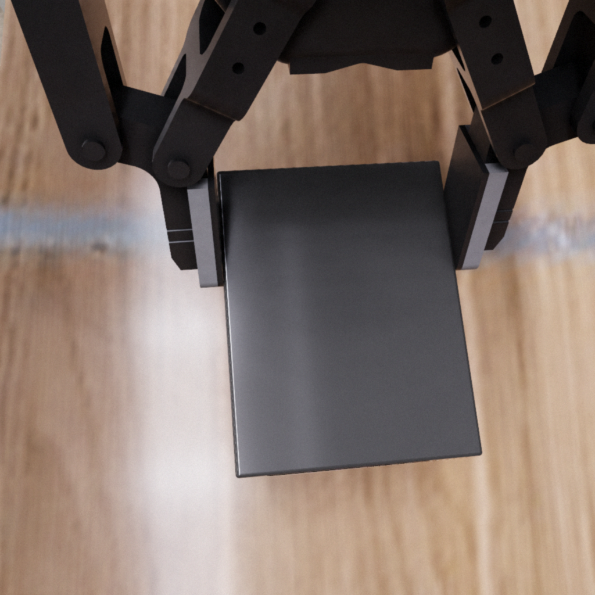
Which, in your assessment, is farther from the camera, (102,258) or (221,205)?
(102,258)

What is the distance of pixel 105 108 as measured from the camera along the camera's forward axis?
5.33 inches

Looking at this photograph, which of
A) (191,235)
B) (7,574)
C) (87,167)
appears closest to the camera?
(87,167)

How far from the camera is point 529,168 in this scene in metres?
0.301

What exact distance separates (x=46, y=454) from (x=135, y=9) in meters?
0.207

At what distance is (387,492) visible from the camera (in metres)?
0.264

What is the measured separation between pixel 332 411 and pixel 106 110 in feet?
0.311

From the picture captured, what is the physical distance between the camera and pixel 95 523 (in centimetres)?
25.3

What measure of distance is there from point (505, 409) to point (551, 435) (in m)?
0.022

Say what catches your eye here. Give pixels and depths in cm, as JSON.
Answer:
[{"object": "black flat box", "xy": [304, 324], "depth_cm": 17.9}]

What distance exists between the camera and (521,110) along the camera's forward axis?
0.483 feet

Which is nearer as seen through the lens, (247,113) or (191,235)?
(191,235)

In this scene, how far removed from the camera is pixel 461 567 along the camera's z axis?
0.260 m

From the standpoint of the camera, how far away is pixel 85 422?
0.858 feet

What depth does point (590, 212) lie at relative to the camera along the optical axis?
11.74 inches

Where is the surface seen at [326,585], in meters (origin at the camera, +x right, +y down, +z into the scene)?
(0.011, 0.115, 0.255)

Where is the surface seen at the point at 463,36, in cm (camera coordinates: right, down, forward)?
(3.3, -5.2, 12.7)

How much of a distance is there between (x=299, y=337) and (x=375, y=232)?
0.126ft
